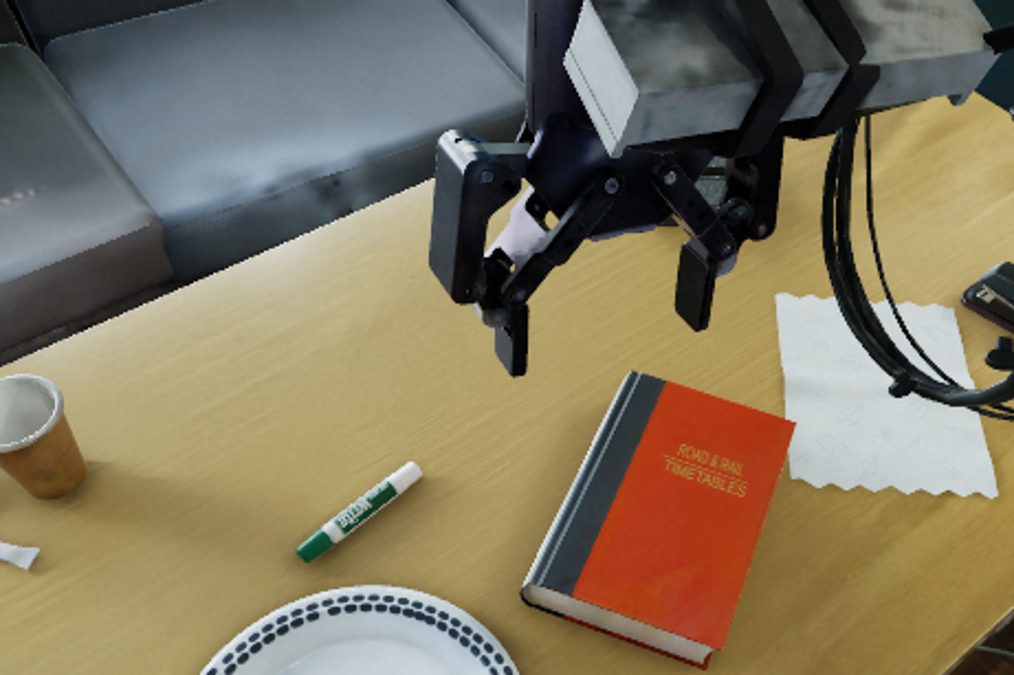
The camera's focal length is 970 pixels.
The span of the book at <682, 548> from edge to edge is 16.0 centimeters.
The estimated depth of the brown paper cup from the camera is 81.9 centimeters.
